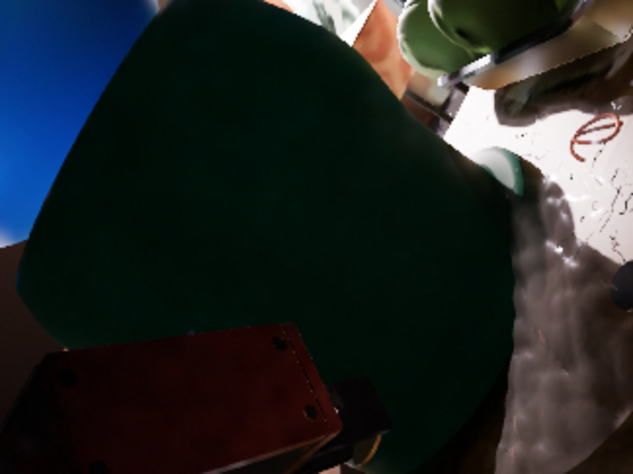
Query: i need the depth for the clear plastic bag located at (x=630, y=184)
Answer in inches. Just the number.
Result: 11.0
Query: i need the depth for pixel (x=92, y=424)
Answer in inches. Just the number.
Result: 7.1
Query: i need the depth for pixel (x=198, y=151)
Answer in inches. Just the number.
Result: 13.0
Query: i need the depth for pixel (x=12, y=467)
Answer in inches. Just the number.
Result: 8.1
Query: i need the depth for pixel (x=387, y=447)
Answer in inches. Just the number.
Result: 15.6
